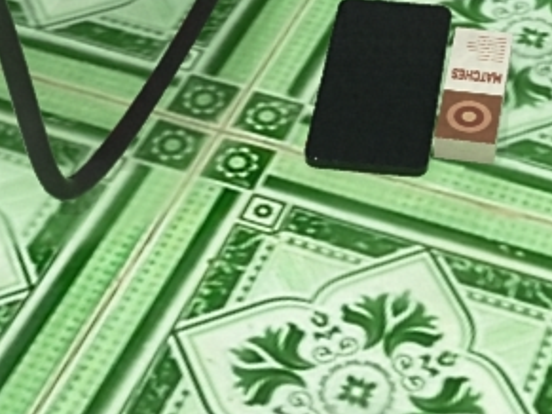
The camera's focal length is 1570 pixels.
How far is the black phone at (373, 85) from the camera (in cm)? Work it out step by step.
Physical size ≈ 10.8 cm
Opposite edges: (321, 77), (440, 96)
Size in pixels = √((440 − 321)² + (96 − 77)²) = 121 px
Depth = focal length × physical size / size in pixels = 1570 × 10.8 / 121 = 140.1 cm
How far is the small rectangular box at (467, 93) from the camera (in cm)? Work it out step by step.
Physical size ≈ 5.4 cm
Opposite edges: (444, 90), (504, 100)
Size in pixels = √((504 − 444)² + (100 − 90)²) = 61 px
Depth = focal length × physical size / size in pixels = 1570 × 5.4 / 61 = 139.0 cm
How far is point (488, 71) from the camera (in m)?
1.385
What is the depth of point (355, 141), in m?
1.340
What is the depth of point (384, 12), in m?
1.456
